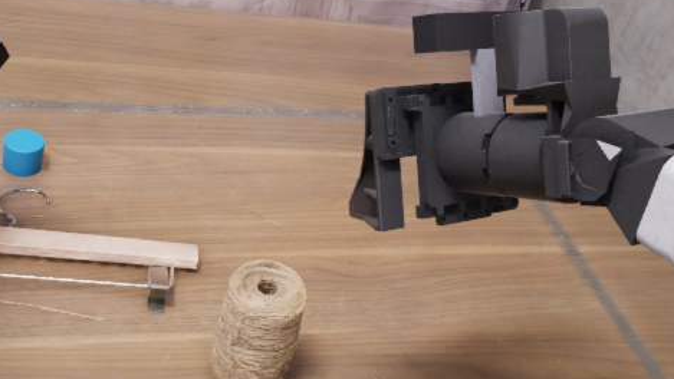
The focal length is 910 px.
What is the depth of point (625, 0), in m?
1.394
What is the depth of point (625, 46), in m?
1.387
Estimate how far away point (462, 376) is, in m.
0.890
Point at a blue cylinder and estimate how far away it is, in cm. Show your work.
Location: (28, 152)
Opposite edges: (23, 129), (23, 176)
Size in the image = 176 − 129 = 47 px
Real size ≈ 5.0 cm
Distance = focal length × real size ÷ size in the image = 910 × 5.0 ÷ 47 = 96.8 cm
